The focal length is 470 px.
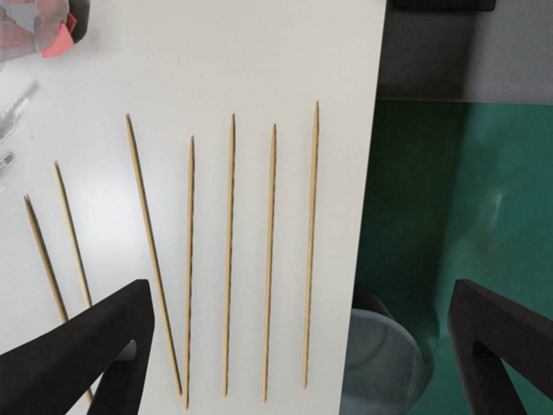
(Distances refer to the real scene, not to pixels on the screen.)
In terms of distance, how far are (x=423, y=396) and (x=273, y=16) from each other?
120.9cm

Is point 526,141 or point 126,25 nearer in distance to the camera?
point 126,25

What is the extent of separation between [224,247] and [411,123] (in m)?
0.769

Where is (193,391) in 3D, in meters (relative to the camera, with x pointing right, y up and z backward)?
(-0.058, -0.127, -0.321)

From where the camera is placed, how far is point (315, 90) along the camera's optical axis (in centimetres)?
24.8

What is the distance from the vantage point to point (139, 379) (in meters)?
0.103

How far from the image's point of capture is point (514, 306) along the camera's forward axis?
90 millimetres

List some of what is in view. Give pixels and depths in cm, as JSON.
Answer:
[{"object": "wooden stick", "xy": [138, 176], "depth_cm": 26.2}]

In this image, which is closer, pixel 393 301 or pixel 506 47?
pixel 506 47

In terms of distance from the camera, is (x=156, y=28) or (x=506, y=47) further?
(x=506, y=47)

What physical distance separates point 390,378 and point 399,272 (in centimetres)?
24.6

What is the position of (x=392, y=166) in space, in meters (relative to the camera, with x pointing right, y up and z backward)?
(0.248, 0.087, -0.991)

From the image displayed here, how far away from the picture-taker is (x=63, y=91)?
24.8 centimetres

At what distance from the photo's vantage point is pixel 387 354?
43.93 inches

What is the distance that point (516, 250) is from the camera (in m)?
1.064

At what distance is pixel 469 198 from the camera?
1.018 m

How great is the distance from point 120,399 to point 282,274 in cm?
19.6

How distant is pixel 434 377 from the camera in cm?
119.4
